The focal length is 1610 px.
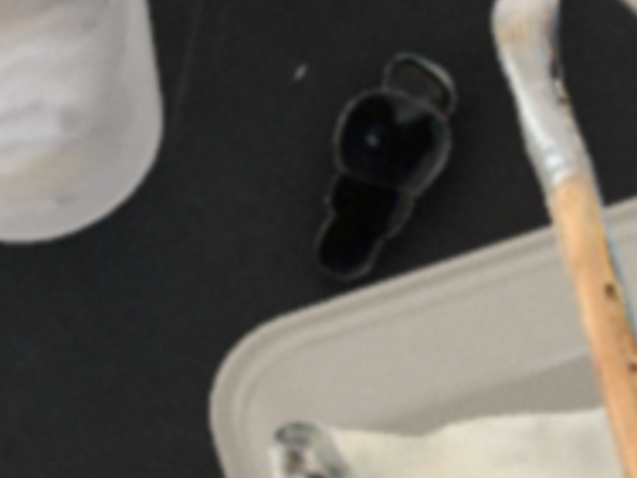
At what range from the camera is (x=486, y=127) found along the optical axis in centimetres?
37.8

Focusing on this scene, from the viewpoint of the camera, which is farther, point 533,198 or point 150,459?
point 533,198

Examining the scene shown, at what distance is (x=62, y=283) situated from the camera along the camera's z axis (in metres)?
0.369

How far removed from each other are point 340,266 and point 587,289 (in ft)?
0.224

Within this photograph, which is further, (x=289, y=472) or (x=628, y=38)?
(x=628, y=38)

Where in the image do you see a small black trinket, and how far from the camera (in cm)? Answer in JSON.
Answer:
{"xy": [391, 171], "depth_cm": 35.7}

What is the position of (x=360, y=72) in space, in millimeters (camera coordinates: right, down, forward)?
(10, -40, 389)

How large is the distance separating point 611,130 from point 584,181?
2.39 inches

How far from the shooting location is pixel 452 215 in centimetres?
36.8

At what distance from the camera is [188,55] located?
397mm

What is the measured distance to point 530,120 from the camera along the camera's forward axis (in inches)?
12.89

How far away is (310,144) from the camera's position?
1.249 ft

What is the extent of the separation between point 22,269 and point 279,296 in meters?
0.061

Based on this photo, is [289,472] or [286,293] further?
[286,293]

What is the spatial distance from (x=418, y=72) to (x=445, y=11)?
36 millimetres

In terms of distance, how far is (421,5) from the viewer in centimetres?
39.7

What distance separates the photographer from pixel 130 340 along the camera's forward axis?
0.360 meters

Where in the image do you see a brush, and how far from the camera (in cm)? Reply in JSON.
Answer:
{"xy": [621, 371], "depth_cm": 29.6}

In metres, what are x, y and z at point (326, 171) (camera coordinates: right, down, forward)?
(0.002, -0.016, 0.377)

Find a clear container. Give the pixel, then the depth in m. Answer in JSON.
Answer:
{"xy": [45, 49], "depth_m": 0.307}
